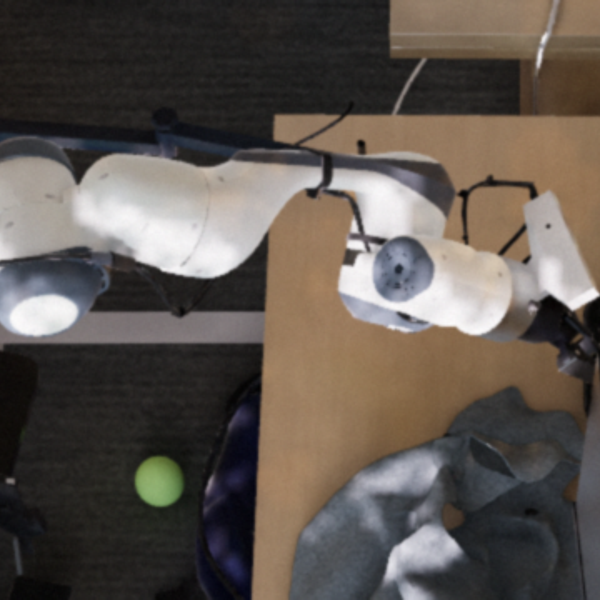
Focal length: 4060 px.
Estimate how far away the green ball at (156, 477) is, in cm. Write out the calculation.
True span ≈ 6.8 cm
Opposite edges: (141, 463), (178, 499)
Apparent span = √((178 − 141)² + (499 − 463)²) = 52 px
Depth = focal length × true span / apparent span = 4060 × 6.8 / 52 = 530.9 cm
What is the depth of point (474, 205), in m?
4.728
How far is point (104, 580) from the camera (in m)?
5.296
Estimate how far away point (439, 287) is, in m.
4.154
